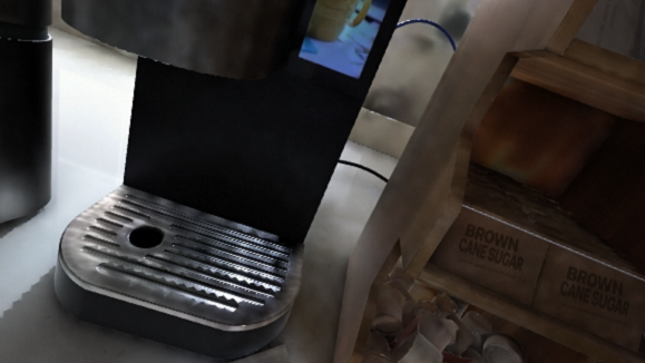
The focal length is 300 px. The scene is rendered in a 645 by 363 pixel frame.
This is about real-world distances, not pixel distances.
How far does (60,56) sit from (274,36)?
776mm

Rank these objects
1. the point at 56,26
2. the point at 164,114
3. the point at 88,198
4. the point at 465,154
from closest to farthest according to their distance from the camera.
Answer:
the point at 465,154, the point at 164,114, the point at 88,198, the point at 56,26

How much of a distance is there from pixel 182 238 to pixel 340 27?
231 millimetres

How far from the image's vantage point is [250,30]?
0.155m

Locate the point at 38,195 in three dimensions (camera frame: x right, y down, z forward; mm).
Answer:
(-270, 13, 270)

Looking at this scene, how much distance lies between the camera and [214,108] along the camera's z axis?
26.4 centimetres

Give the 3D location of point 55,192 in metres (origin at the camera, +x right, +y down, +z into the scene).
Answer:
(-0.290, 0.011, 0.308)

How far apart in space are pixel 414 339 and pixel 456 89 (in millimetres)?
193

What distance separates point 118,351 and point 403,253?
0.211 metres

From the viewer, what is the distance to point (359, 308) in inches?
9.98

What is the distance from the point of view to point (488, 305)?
0.186 m

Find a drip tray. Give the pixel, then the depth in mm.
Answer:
(185,257), 253 mm

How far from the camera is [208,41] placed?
143 mm

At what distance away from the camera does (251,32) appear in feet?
0.512

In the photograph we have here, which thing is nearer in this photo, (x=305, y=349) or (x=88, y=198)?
(x=305, y=349)

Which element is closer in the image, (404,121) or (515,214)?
(515,214)

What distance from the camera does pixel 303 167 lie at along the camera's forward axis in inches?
11.38

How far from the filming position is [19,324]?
20.1 cm
